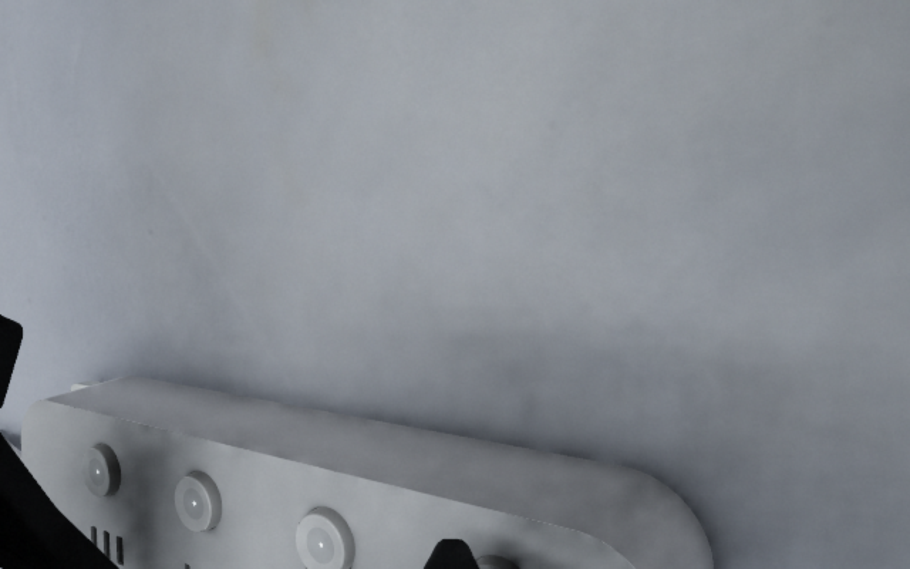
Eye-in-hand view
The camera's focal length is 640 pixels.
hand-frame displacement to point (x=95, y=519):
Left by 10 centimeters / down by 4 centimeters / forward by 7 centimeters.
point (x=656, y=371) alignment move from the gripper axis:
Right by 4 centimeters / up by 2 centimeters.
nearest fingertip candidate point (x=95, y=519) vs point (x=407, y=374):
Point (x=407, y=374).
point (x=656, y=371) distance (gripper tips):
6 centimeters.
